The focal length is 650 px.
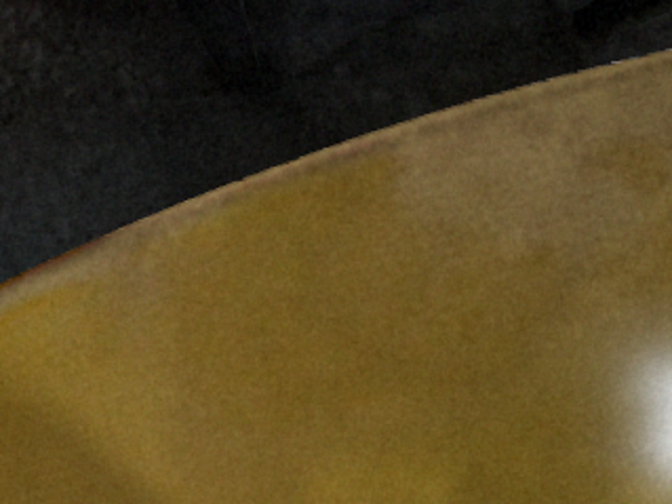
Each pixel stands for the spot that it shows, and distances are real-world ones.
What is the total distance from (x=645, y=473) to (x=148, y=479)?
3.07 inches

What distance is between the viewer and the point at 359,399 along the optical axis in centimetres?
8.8

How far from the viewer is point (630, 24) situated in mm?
519

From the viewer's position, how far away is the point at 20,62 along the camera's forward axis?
54.4 cm

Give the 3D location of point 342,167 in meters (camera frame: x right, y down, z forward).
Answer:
(0.001, -0.011, 0.085)

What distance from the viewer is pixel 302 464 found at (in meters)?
0.088

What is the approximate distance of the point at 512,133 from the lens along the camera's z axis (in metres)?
0.087

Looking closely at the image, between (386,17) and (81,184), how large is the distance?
12.32 inches

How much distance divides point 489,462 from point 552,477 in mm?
11

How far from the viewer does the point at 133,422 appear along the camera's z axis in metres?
0.085

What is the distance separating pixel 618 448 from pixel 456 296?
3.7 centimetres

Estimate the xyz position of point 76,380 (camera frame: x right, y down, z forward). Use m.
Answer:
(-0.036, 0.017, 0.084)

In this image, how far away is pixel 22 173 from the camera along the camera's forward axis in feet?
1.814

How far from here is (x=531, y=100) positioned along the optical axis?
86mm

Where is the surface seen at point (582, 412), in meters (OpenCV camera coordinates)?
(0.037, 0.023, 0.091)

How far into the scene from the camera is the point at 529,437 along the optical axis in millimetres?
90
